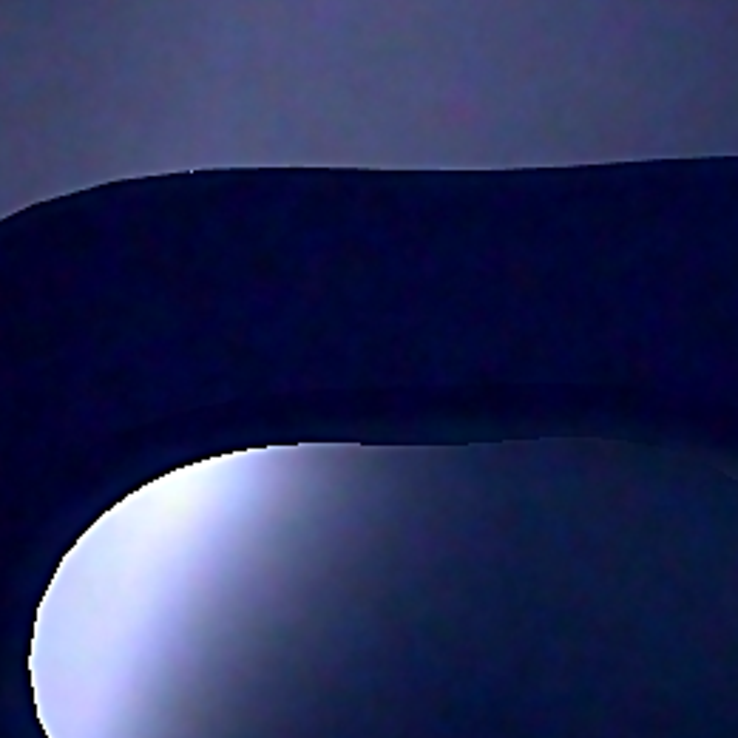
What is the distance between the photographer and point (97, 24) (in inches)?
2.86

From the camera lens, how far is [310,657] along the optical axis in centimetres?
10.2

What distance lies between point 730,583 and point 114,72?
0.151 feet

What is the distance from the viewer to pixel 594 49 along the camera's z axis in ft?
0.246

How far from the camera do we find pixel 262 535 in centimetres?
10.0

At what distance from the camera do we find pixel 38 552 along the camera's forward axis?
0.099m

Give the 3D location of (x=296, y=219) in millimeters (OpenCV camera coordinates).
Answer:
(-3, -6, 79)

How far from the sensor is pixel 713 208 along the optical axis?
0.080 meters

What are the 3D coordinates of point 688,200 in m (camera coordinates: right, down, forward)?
(0.013, -0.007, 0.080)

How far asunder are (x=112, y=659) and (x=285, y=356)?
0.074 ft

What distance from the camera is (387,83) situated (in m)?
0.075

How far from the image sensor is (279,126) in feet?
0.245

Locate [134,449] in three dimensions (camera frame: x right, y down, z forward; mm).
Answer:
(-11, 4, 97)

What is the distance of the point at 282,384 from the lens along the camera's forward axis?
3.54 inches
